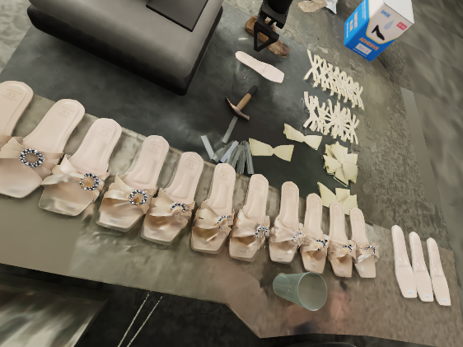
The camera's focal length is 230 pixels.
The finished pink sandal at pixel (170, 218) measures nine centimetres across.
A ruler laid along the finished pink sandal at pixel (170, 218) would read about twenty-five centimetres.
In camera coordinates, the translucent drinking cup has a depth of fifty-seven centimetres.
When the finished pink sandal at pixel (170, 218) and the shoe adhesive can at pixel (388, 16) are compared by camera distance, the farther is the shoe adhesive can.
